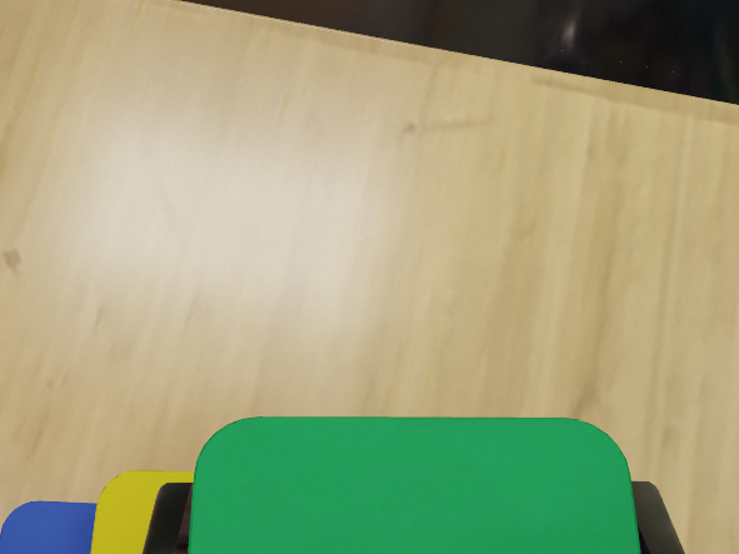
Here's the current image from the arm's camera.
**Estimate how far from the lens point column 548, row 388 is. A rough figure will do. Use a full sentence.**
The distance from the camera to point column 548, row 388 is 38 centimetres.

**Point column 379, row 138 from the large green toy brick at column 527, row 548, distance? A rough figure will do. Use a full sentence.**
The Euclidean distance from point column 379, row 138 to the large green toy brick at column 527, row 548 measures 30 centimetres.

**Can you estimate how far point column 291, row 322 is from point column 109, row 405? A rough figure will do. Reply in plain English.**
Straight-line distance, point column 109, row 405 to point column 291, row 322: 7 centimetres.

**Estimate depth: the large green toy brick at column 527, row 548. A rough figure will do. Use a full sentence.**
The range from the camera to the large green toy brick at column 527, row 548 is 14 centimetres.

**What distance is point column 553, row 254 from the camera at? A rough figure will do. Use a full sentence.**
The distance from the camera to point column 553, row 254 comes out to 40 centimetres.

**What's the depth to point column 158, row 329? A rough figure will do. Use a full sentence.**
The range from the camera to point column 158, row 329 is 38 centimetres.

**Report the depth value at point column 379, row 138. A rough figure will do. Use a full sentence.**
By my estimate, point column 379, row 138 is 42 centimetres from the camera.

